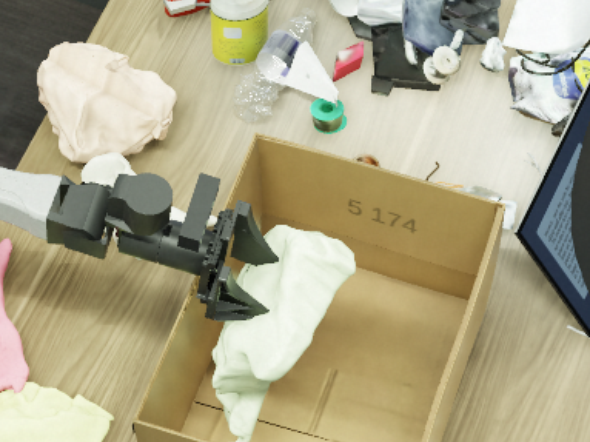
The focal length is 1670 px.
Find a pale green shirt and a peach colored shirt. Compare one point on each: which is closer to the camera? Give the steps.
Pale green shirt: pixel (271, 354), depth ≈ 200.3 cm
Peach colored shirt: pixel (100, 77), depth ≈ 248.8 cm
Depths: 200.3 < 248.8
Closer to the camera: pale green shirt
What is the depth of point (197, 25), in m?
2.671
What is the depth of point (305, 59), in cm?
257.1
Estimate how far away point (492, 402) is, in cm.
238.2
